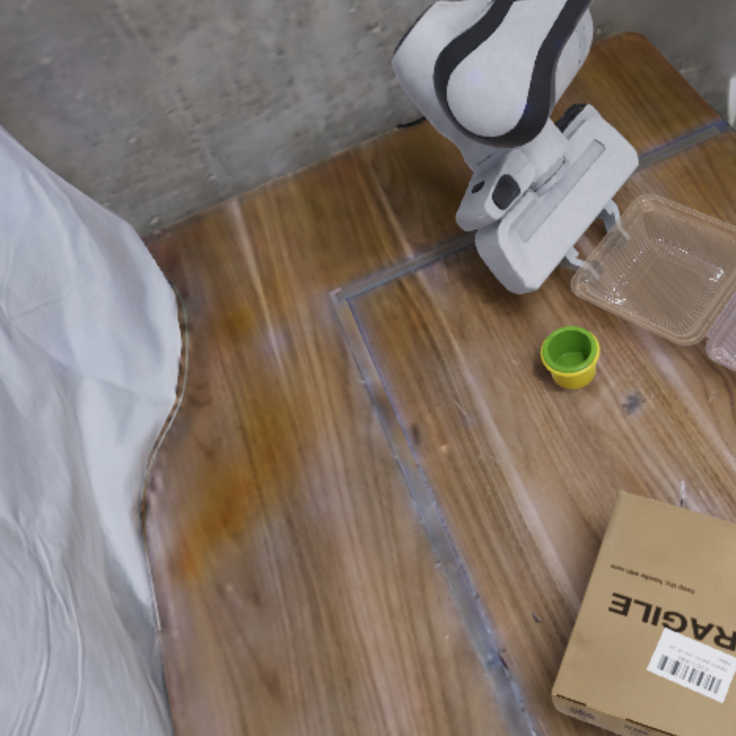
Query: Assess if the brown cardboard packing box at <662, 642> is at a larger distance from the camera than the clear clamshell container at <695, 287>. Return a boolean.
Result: false
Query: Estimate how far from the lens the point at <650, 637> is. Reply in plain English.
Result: 58.7 cm from the camera.
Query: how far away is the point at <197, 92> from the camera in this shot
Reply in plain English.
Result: The camera is 98.9 cm from the point at <197, 92>.
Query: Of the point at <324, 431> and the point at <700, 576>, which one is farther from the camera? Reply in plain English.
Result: the point at <324, 431>
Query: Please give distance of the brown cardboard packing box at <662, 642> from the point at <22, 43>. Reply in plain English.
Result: About 81.0 cm apart.
